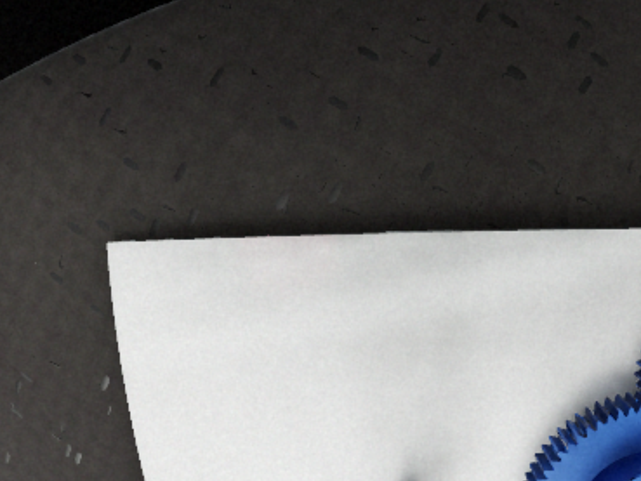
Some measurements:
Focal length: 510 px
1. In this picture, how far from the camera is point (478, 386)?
The camera is 12.3 cm from point (478, 386).
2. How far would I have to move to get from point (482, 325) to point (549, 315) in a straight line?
Around 1.8 cm, point to point.
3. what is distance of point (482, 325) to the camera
Maybe 12.1 cm.
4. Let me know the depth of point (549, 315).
The depth is 11.8 cm.
